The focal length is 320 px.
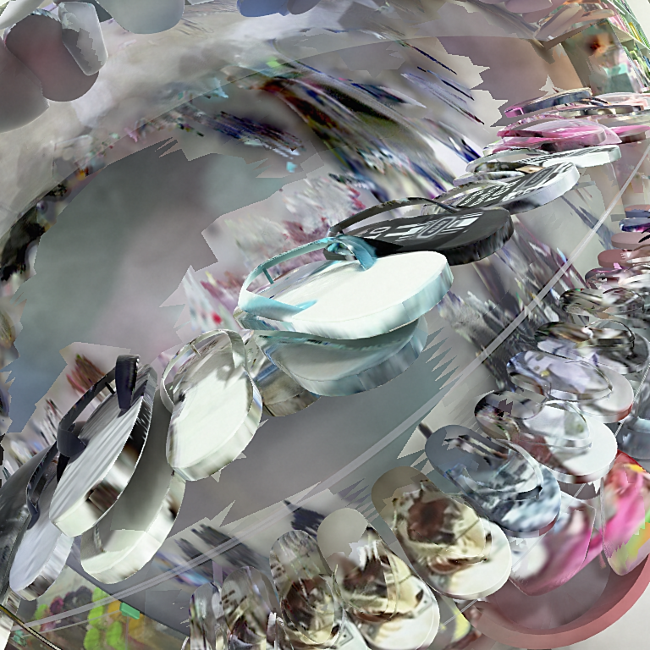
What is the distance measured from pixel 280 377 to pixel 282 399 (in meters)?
0.03

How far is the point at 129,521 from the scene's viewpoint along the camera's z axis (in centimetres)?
12.0

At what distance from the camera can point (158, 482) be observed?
14.5cm

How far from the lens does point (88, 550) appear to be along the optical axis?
10.6cm

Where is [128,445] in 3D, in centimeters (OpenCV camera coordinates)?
(-9.3, 5.7, 12.3)

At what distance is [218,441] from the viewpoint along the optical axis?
15.0 cm

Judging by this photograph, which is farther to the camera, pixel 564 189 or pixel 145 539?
pixel 564 189

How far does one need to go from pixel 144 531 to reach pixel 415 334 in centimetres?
15.8

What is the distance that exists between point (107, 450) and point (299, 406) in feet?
0.36

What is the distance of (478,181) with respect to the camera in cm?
29.8

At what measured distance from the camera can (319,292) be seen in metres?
0.20

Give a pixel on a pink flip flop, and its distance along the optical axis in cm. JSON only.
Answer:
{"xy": [597, 134], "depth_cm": 22.2}

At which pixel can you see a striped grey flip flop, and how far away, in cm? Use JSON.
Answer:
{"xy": [76, 504], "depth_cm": 8.7}

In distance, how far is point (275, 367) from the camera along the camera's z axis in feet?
0.76

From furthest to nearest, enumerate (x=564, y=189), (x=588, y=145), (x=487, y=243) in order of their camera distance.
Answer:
(x=588, y=145) > (x=564, y=189) > (x=487, y=243)

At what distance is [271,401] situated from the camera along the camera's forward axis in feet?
0.61

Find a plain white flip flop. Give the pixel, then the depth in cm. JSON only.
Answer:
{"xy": [210, 386], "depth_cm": 23.4}

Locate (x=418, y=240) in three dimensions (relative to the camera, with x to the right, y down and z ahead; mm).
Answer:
(64, -57, 205)

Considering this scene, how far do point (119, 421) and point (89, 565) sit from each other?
9.0 cm

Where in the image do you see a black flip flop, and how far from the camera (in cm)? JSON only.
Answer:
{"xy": [470, 242], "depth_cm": 15.6}

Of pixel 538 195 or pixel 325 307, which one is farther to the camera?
pixel 538 195
